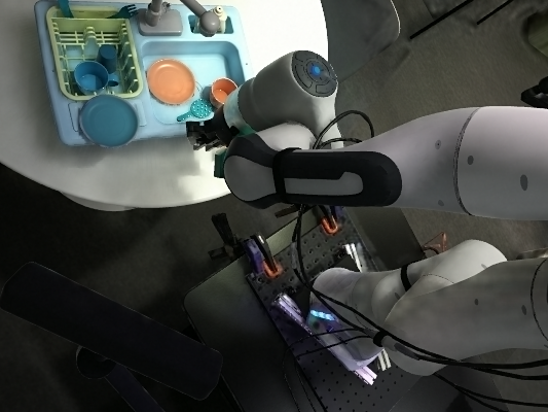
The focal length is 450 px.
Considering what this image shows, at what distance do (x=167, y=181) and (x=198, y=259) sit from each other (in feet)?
3.692

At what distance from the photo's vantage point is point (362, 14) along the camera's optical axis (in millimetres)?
1605

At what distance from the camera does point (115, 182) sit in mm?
902

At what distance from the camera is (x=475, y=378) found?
46.73 inches

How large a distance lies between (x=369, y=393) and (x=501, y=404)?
1.465 ft

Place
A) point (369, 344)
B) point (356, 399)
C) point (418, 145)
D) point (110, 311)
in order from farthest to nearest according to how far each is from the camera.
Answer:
point (356, 399) → point (369, 344) → point (418, 145) → point (110, 311)

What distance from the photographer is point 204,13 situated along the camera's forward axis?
71.7 centimetres

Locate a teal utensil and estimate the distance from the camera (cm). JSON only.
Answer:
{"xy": [202, 109], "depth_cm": 95.2}

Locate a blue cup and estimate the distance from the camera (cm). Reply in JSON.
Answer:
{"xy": [99, 78], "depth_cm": 87.6}

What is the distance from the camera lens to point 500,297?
1.768 feet

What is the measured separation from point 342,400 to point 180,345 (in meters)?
0.752

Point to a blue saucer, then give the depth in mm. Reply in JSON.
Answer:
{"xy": [99, 114], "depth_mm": 809}

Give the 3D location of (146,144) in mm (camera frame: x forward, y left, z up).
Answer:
(939, 263, 127)

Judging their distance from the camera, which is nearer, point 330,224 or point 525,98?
point 525,98

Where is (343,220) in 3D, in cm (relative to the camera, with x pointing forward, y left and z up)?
(108.6, -17.0, -3.6)

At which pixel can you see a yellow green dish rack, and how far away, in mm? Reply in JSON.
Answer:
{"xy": [96, 19], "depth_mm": 836}

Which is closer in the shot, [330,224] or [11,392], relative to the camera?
[330,224]

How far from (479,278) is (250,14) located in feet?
2.704

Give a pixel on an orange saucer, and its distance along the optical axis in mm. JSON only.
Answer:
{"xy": [173, 77], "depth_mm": 942}

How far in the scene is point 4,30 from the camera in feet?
2.851

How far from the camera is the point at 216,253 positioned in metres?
1.159

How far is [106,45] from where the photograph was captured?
84.3 centimetres
